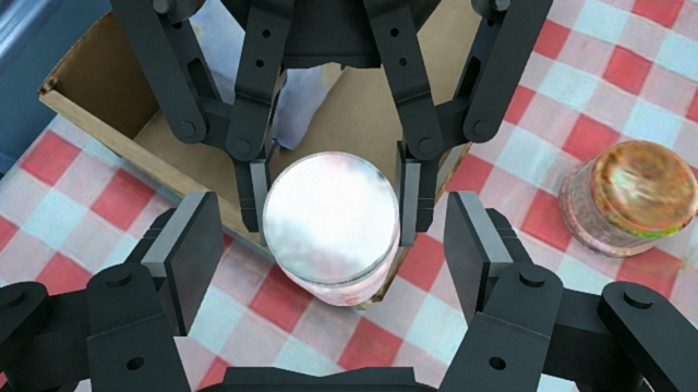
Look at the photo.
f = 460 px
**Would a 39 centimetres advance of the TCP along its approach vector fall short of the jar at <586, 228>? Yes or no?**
No

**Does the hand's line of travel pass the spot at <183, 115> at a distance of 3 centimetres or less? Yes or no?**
No

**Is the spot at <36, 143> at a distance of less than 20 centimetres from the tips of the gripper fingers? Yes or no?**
No

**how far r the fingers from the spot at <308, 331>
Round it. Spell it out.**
Twenty-four centimetres

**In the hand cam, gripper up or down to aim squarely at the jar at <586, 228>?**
Down

